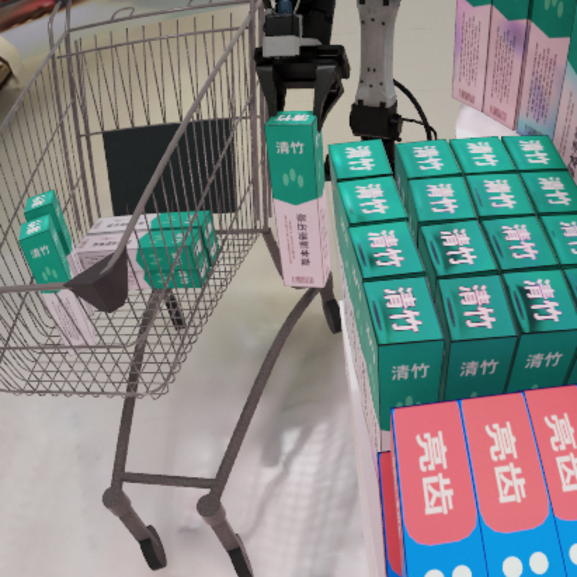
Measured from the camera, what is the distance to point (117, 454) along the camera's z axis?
1.17 metres

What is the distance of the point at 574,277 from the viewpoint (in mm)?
363

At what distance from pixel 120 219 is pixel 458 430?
2.879 feet

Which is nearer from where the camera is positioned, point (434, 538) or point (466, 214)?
point (434, 538)

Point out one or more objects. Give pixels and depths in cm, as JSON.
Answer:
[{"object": "grey metal shopping cart", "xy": [157, 186], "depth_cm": 115.3}]

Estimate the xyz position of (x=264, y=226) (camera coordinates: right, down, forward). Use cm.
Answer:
(-4.5, -11.6, 113.6)

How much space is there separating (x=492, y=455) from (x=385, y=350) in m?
0.09

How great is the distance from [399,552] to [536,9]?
18.63 inches

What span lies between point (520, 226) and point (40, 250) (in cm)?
65.1

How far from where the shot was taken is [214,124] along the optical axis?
108.7cm

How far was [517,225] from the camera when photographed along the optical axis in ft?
1.32

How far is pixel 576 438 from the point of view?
308mm

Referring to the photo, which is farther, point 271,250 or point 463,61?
point 271,250

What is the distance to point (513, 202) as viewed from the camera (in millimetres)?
422

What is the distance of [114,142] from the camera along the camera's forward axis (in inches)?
44.69

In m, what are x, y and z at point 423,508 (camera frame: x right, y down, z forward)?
(0.070, 0.113, 0.293)

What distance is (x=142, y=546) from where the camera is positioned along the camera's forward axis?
1.17m

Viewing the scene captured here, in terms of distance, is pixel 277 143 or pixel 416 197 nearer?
pixel 416 197
